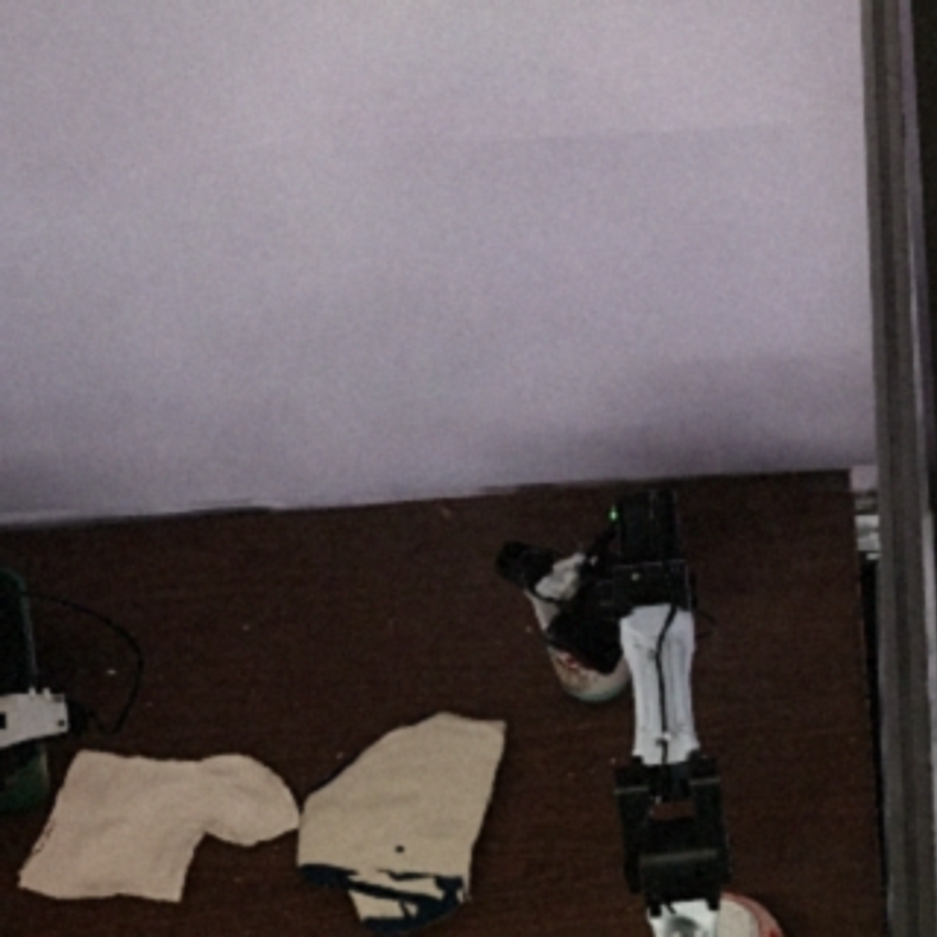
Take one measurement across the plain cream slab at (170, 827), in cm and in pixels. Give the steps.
Physical size ≈ 23.0 cm
Endpoints: (47, 823), (283, 832)
Apparent size = √((283 - 47)² + (832 - 823)²) = 236 px
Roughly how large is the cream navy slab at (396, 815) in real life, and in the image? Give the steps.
Physical size ≈ 17.0 cm
Endpoints: (310, 795), (477, 835)
Apparent size = √((477 - 310)² + (835 - 795)²) = 172 px
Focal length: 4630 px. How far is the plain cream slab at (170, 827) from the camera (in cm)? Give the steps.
Distance from the camera = focal length · physical size / apparent size = 4630 · 23.0 / 236 = 451.2 cm
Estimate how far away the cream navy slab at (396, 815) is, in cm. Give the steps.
Distance from the camera = focal length · physical size / apparent size = 4630 · 17.0 / 172 = 457.6 cm
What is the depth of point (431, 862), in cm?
437.2
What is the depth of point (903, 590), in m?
3.32
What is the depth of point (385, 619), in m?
4.54
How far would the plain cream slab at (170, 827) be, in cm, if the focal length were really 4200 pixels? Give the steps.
Distance from the camera = focal length · physical size / apparent size = 4200 · 23.0 / 236 = 409.3 cm
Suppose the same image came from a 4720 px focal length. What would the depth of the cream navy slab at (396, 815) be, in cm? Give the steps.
Distance from the camera = focal length · physical size / apparent size = 4720 · 17.0 / 172 = 466.5 cm
